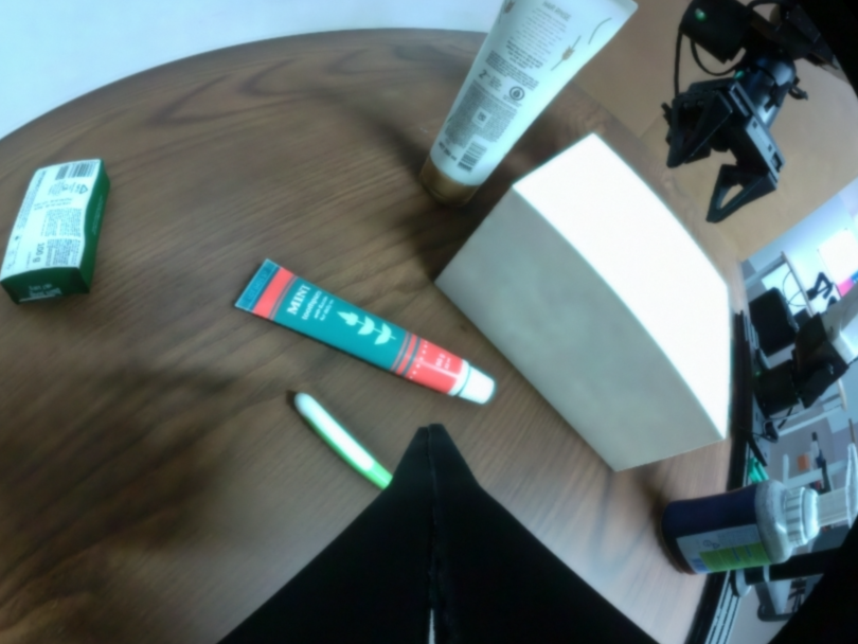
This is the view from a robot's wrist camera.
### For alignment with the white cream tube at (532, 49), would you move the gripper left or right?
right

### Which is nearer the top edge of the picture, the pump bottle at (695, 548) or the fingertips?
the fingertips

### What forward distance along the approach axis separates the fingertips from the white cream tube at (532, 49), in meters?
0.165

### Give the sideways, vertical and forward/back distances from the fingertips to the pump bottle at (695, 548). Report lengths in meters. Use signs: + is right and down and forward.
(0.210, 0.162, 0.033)

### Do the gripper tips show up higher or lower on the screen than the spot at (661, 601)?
higher

